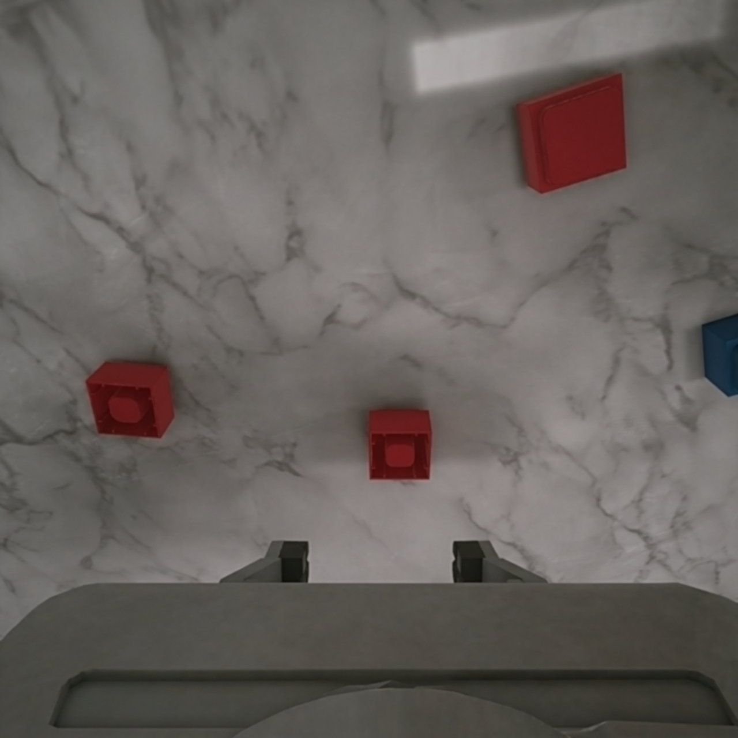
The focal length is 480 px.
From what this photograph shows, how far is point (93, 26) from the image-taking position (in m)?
0.18

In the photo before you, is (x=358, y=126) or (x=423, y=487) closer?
(x=358, y=126)

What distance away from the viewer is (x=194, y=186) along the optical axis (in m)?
0.20

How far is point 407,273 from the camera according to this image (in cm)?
22.1

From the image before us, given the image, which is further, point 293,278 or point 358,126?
point 293,278

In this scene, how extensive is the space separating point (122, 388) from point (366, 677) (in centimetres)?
18.7

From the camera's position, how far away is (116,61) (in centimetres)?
18.3

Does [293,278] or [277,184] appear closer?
[277,184]

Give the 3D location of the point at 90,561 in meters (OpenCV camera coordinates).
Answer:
(-0.190, 0.131, 0.326)

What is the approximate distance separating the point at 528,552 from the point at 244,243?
0.843 feet

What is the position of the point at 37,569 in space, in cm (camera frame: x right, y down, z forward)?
(-22.9, 13.9, 33.1)

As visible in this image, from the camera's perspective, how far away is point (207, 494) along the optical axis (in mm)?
293

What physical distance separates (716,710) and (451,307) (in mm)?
167

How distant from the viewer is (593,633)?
122 millimetres

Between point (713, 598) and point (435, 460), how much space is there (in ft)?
0.50

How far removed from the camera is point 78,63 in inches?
7.21

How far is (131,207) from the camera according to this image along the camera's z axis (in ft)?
0.69

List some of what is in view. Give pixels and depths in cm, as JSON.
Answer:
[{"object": "red block", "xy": [123, 403], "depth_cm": 23.3}]
